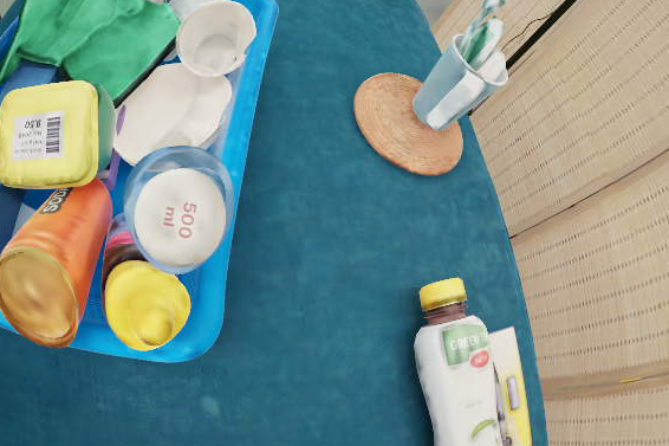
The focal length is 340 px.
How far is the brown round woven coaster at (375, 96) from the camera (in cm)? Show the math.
Physical size ≈ 15.3 cm
Edges: (366, 80), (448, 171)
Apparent size = √((448 − 366)² + (171 − 80)²) = 122 px
Distance from the camera = focal length × physical size ÷ apparent size = 340 × 15.3 ÷ 122 = 42.6 cm
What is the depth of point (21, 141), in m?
0.158
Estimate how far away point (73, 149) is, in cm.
16.9
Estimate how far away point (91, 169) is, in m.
0.173
